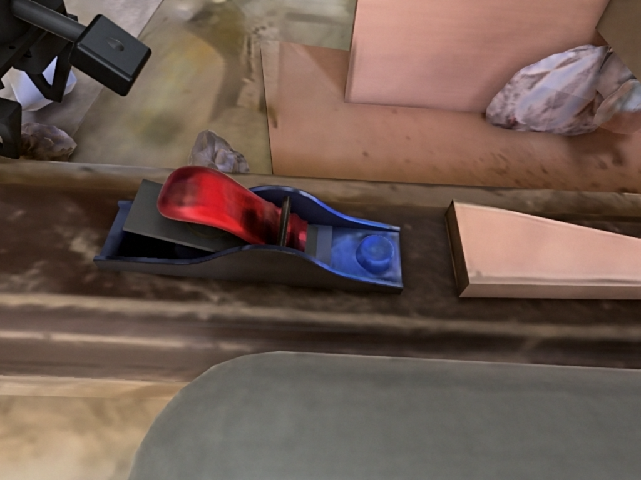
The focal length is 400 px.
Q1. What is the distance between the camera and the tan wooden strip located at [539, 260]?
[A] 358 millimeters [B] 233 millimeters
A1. [B]

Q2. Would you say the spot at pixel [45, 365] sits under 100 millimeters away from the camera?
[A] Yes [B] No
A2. [B]

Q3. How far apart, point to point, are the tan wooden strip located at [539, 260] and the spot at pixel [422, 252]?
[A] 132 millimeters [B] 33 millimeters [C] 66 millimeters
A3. [C]

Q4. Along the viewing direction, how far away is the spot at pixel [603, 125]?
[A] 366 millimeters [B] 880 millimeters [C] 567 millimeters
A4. [A]

